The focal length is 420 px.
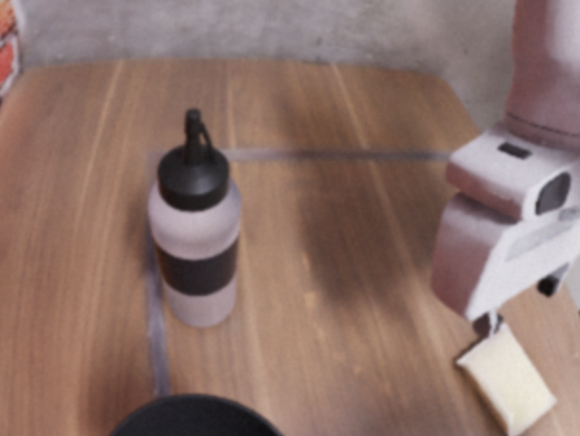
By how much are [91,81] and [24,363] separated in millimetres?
408

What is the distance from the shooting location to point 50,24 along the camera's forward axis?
1.696ft

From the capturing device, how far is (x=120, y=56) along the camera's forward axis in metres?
0.59

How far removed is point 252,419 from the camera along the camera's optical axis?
0.17 meters

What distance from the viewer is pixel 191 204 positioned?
0.786ft

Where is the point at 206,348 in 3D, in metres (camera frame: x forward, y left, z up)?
(0.345, 0.074, -0.111)

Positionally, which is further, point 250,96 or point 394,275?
point 250,96

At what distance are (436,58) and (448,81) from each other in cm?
6.4

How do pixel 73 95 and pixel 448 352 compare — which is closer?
pixel 448 352

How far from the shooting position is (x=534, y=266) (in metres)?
0.25

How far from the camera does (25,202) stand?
0.41 metres

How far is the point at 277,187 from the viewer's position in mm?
472

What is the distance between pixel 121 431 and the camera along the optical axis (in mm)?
151

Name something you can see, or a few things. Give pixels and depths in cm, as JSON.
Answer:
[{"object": "squeeze bottle", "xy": [214, 262], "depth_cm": 27.8}]

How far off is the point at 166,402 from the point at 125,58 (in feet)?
1.91

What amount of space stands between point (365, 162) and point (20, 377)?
17.83 inches

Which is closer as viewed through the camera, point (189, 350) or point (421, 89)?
point (189, 350)

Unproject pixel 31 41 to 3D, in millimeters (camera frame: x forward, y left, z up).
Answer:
(528, 409, 271)
